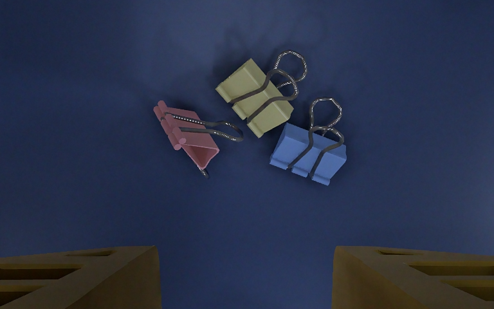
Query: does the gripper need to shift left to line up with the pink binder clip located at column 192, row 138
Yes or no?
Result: yes
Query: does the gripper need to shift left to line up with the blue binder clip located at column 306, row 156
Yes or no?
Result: no
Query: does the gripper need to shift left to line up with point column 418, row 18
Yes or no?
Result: no
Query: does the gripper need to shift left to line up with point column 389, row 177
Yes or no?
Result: no
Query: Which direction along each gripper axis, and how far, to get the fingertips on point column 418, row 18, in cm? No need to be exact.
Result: right by 4 cm; up by 3 cm; forward by 5 cm
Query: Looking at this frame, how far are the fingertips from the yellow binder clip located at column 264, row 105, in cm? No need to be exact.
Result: about 5 cm
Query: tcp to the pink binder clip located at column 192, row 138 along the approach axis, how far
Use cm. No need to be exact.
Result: about 4 cm
